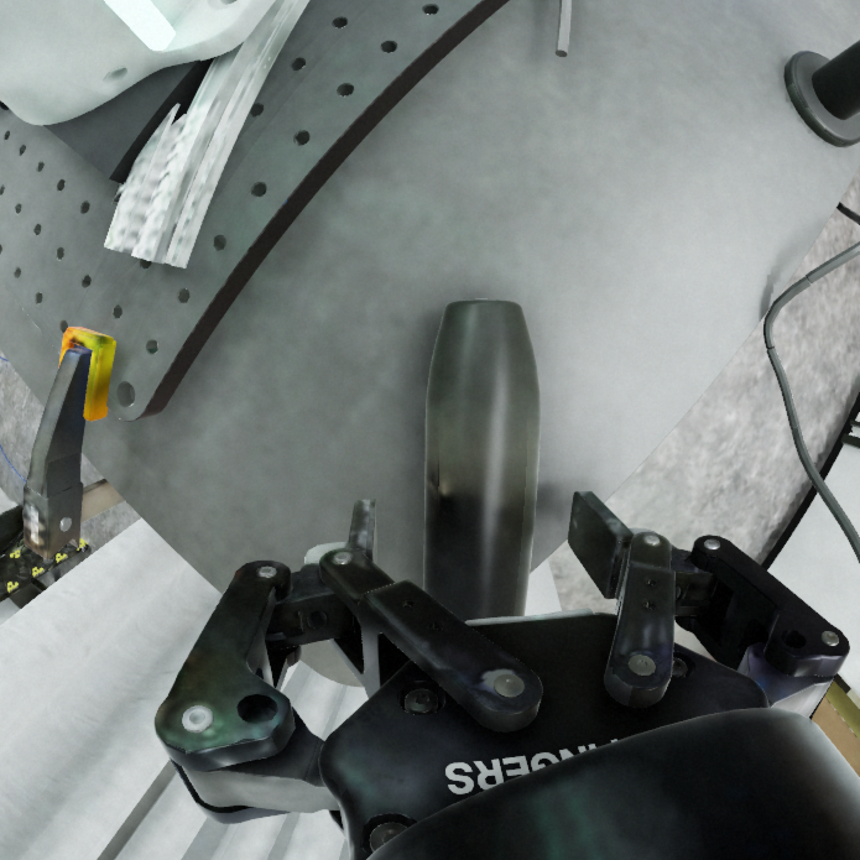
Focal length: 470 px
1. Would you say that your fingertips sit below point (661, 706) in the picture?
No.
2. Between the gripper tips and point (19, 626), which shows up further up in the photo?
In the photo, the gripper tips appear further up.
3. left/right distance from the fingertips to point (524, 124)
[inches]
Just about 0.9 in right.
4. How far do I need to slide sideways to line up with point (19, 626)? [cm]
Looks like 28.2 cm left.
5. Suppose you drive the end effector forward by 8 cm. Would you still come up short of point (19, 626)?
no
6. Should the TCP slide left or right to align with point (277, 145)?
Left, I think.
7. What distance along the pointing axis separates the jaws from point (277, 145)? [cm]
That'd be 2.3 cm.
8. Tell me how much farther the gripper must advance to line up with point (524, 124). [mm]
Roughly 24 mm ahead of the tips.
